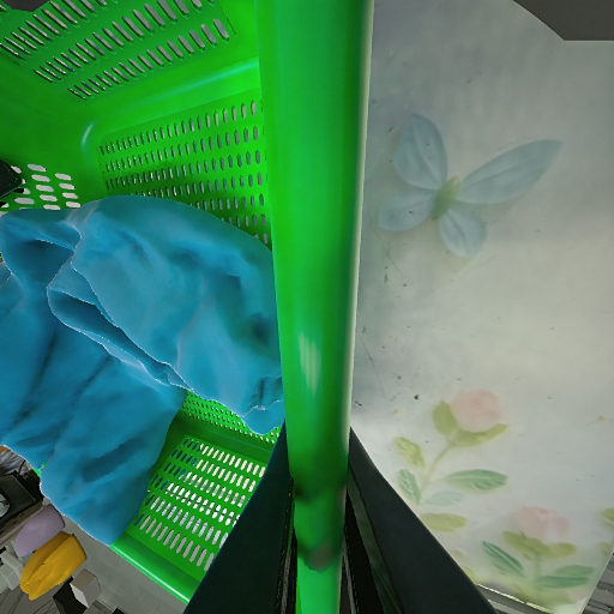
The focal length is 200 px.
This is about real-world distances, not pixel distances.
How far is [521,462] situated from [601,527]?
0.271 ft

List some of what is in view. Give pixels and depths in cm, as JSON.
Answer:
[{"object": "green plastic basket", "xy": [288, 47], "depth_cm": 2.6}]

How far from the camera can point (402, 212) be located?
0.167 metres

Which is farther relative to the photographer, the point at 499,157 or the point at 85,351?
the point at 85,351

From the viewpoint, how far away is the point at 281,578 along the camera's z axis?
0.117ft

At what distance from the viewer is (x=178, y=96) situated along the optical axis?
0.125 metres

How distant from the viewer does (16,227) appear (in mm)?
121

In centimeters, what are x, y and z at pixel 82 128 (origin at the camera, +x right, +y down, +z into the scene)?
(-17.3, -13.7, 15.2)

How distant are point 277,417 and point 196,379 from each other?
71mm

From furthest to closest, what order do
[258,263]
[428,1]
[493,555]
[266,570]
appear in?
[493,555], [428,1], [258,263], [266,570]

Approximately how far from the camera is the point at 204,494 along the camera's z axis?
190 mm

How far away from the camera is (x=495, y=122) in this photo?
0.139 meters

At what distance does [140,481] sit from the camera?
0.646 feet

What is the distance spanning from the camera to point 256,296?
11.0 cm

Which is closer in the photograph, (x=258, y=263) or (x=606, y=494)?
(x=258, y=263)

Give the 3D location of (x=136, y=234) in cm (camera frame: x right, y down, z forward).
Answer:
(-9.8, -4.2, 11.3)

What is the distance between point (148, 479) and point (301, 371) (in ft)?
0.925

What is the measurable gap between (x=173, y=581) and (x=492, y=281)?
33.8 cm
